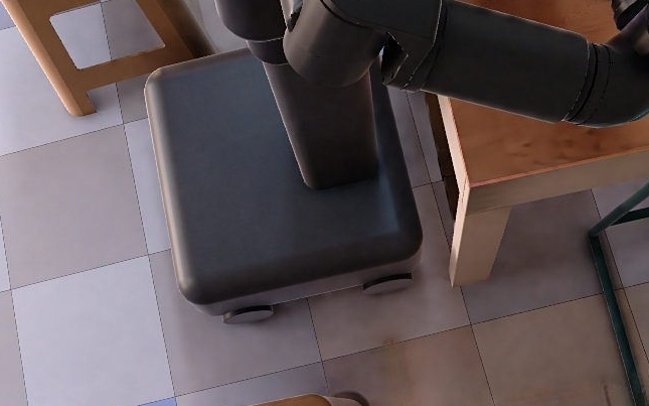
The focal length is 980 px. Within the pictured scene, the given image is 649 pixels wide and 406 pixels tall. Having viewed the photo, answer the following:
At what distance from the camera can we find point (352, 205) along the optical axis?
176.1 centimetres

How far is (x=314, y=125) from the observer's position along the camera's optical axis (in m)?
1.474

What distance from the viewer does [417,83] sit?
2.883 ft

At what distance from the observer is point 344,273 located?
177.1 centimetres

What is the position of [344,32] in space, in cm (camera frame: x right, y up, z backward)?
(1.6, 14.1, -82.6)

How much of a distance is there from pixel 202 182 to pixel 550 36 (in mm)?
1009

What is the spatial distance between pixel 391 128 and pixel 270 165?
0.233 metres

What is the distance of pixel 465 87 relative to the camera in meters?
0.884

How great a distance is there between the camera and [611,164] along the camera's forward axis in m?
1.339

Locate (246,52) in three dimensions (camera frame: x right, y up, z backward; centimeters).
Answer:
(-14.9, 28.3, -186.9)

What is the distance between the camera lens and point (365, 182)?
69.71 inches

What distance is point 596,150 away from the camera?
1.290 metres

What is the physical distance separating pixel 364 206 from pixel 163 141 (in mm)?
399

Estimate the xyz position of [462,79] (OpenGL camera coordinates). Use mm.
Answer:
(121, 109, -877)

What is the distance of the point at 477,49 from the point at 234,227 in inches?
37.99

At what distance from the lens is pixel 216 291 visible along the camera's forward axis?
1.755 m
